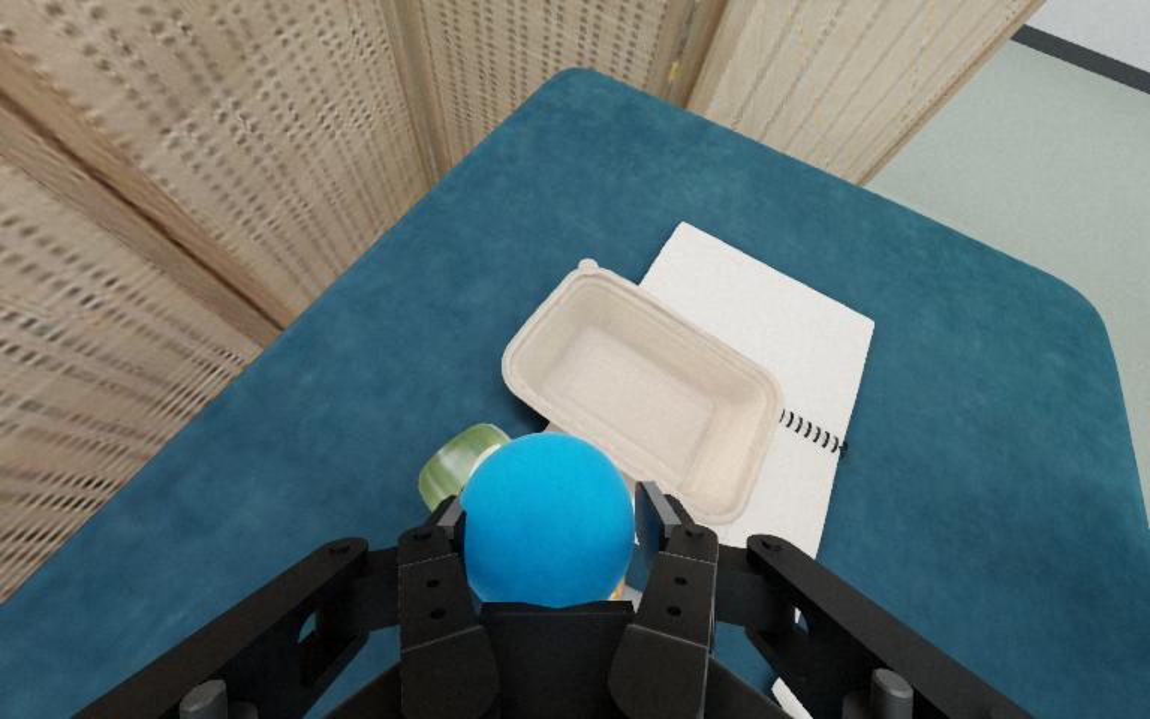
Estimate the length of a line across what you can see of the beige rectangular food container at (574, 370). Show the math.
Physical size ~ 18.9 cm
Edge pixels: (533, 313), (762, 465)
Size in the image = sqrt((762 - 533)**2 + (465 - 313)**2) = 275 px
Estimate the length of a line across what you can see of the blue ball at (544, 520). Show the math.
Physical size ~ 5.3 cm
Edge pixels: (465, 527), (634, 513)
Size in the image = sqrt((634 - 465)**2 + (527 - 513)**2) = 170 px
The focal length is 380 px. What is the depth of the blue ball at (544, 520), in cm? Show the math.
Distance from the camera = focal length * physical size / size in the image = 380 * 5.3 / 170 = 11.8 cm
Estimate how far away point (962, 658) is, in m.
0.265
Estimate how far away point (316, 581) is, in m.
0.082
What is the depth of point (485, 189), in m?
0.390
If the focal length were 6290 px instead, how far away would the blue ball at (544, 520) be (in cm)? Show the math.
Distance from the camera = focal length * physical size / size in the image = 6290 * 5.3 / 170 = 196.1 cm
